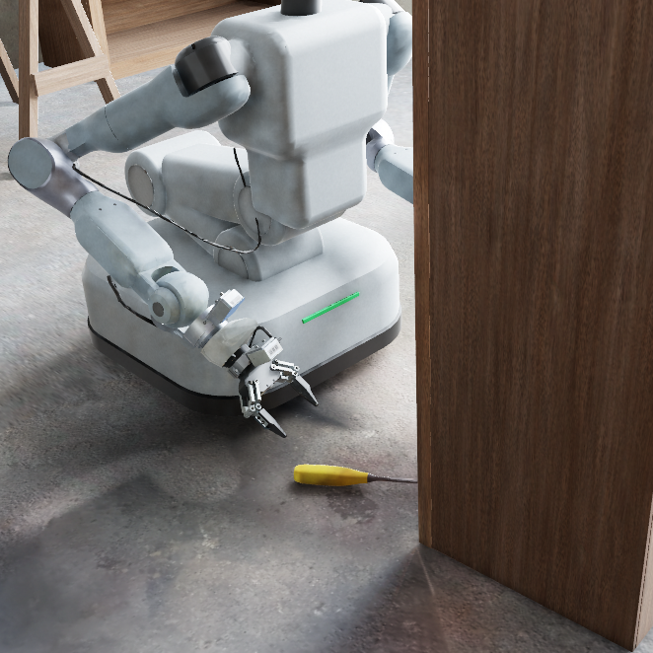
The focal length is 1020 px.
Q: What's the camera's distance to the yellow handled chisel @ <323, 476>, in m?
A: 1.90 m
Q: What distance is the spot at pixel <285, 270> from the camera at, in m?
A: 2.11 m
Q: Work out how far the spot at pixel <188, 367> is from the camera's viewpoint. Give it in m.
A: 2.02 m
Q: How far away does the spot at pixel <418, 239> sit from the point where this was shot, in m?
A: 1.48 m
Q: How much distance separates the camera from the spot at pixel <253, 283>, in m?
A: 2.07 m
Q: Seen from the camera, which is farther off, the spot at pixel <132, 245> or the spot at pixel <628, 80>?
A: the spot at pixel <132, 245>
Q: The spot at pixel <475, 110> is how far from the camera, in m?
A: 1.32 m
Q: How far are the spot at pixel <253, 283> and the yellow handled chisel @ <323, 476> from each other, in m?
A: 0.43 m
